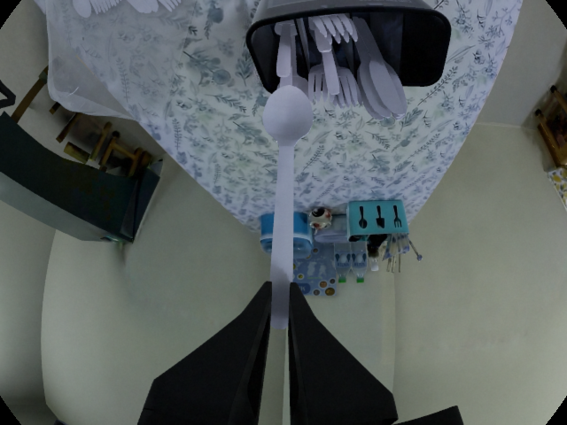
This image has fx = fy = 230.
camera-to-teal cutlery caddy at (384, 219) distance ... 26.3 inches
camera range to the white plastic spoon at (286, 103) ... 5.8 inches
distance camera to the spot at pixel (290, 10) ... 5.5 inches
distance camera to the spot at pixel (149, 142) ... 61.6 inches
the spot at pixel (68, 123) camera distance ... 37.4 inches
